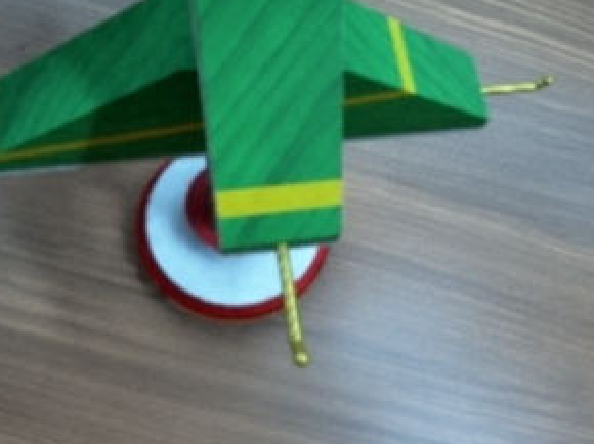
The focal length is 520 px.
Prompt: What's the range from the camera to the big tree tier at (39, 119)?
Response: 153 millimeters.

Prompt: How far back from the lens is the spot at (365, 201)?
Response: 334 millimeters.

Prompt: What's the spatial distance between the big tree tier at (39, 119) and the spot at (87, 205)?
Response: 166 millimeters.

Prompt: Estimate the camera's range to the spot at (87, 205).
Response: 309 millimeters.

Prompt: Please identify which of the spot at (463, 342) and the spot at (60, 440) is nearest the camera.
Response: The spot at (60, 440).

Prompt: What's farther from the viewpoint: the spot at (433, 146) or the spot at (371, 381)?
Response: The spot at (433, 146).

